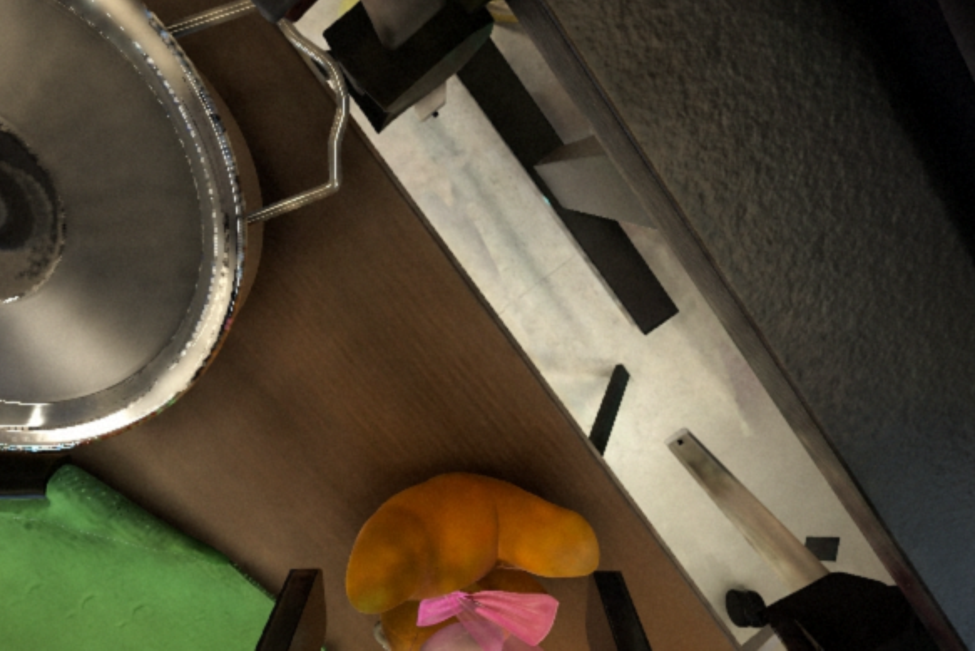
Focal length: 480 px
1. End effector frame, image vertical: up or down toward the spot at pixel (803, 604)?
[a] up
[b] down
b
2. How far ahead, along the approach direction, is the spot at pixel (64, 641) from the gripper fingers?
[a] 22 millimeters
[b] 11 millimeters
b
3. left shift needed to align gripper with the spot at pixel (803, 604)?
[a] Yes
[b] No
b
4. The gripper must shift which way to line up with the spot at pixel (64, 641), left or right?
[a] right
[b] left
b
5. As seen by the hand camera, should the hand move up or down to line up on the spot at pixel (64, 641)?
[a] up
[b] down
b
6. Camera-to-spot at pixel (803, 604) range?
[a] 195 millimeters
[b] 618 millimeters
[c] 421 millimeters
[d] 287 millimeters
a
